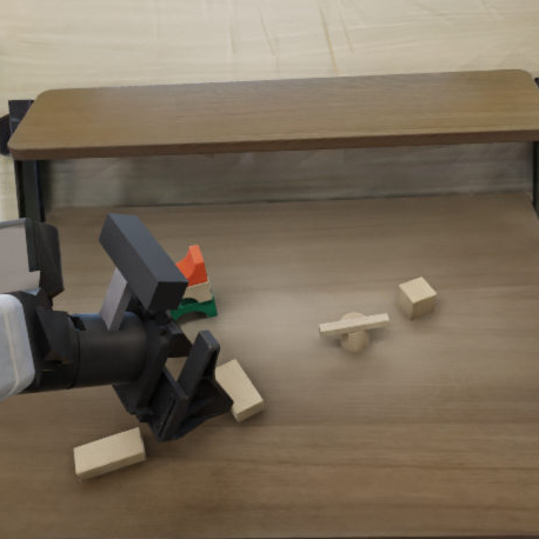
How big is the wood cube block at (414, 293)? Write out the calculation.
Physical size ≈ 3.9 cm
Opposite edges: (410, 281), (423, 315)
Size in pixels = √((423 - 410)² + (315 - 281)²) = 36 px
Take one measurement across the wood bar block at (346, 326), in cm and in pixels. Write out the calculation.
Physical size ≈ 7.1 cm
Opposite edges: (319, 331), (389, 319)
Size in pixels = √((389 - 319)² + (331 - 319)²) = 71 px
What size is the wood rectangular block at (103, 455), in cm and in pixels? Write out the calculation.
Physical size ≈ 6.1 cm
Opposite edges: (75, 465), (143, 442)
Size in pixels = √((143 - 75)² + (465 - 442)²) = 72 px
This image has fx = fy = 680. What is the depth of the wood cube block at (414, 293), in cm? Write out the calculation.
Depth = focal length · physical size / size in pixels = 680 · 3.9 / 36 = 73.7 cm
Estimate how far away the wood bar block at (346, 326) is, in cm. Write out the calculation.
Depth = focal length · physical size / size in pixels = 680 · 7.1 / 71 = 68.0 cm
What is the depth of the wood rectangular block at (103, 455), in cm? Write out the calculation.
Depth = focal length · physical size / size in pixels = 680 · 6.1 / 72 = 57.6 cm
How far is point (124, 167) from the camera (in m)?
0.899
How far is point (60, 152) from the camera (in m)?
0.781
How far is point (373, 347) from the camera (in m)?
0.700
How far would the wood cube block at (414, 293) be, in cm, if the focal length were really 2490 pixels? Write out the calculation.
Depth = focal length · physical size / size in pixels = 2490 · 3.9 / 36 = 269.8 cm
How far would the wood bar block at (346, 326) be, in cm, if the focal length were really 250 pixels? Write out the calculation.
Depth = focal length · physical size / size in pixels = 250 · 7.1 / 71 = 25.0 cm
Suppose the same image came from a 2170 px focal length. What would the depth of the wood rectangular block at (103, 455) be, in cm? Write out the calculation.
Depth = focal length · physical size / size in pixels = 2170 · 6.1 / 72 = 183.8 cm
